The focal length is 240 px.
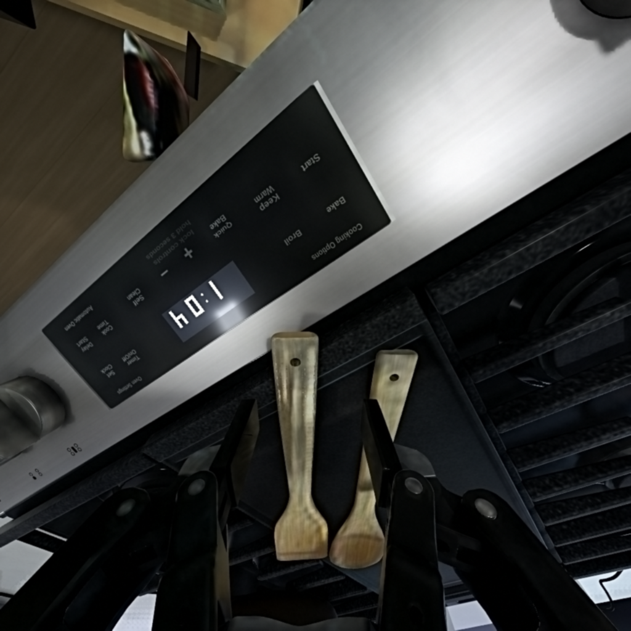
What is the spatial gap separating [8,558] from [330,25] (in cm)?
68.3

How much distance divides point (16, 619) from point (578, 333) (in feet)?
0.774

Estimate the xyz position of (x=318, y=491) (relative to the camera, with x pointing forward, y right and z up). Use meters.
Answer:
(0.220, 0.003, -0.165)

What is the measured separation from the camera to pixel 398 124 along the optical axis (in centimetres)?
11.9

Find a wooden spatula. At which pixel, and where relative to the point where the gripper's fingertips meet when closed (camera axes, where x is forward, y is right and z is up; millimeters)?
[294, 393], offset (27, -10, 0)

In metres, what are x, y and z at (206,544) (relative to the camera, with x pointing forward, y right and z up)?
(0.060, -0.028, -0.059)

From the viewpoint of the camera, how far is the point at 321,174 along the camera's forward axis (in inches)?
5.07

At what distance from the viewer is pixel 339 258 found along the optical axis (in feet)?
0.458

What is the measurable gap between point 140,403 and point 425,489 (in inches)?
8.22

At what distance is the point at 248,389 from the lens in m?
0.158

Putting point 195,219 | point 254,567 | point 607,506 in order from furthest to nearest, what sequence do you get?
point 254,567
point 607,506
point 195,219

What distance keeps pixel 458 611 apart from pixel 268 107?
2.870ft

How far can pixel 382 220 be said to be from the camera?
131mm

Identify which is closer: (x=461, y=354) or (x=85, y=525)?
(x=85, y=525)

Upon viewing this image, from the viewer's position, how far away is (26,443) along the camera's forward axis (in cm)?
18.2

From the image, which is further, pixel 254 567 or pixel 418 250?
pixel 254 567

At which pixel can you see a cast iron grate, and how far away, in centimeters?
(126, 469), 19.3 centimeters

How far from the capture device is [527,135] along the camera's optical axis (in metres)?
0.114

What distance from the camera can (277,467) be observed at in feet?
0.664
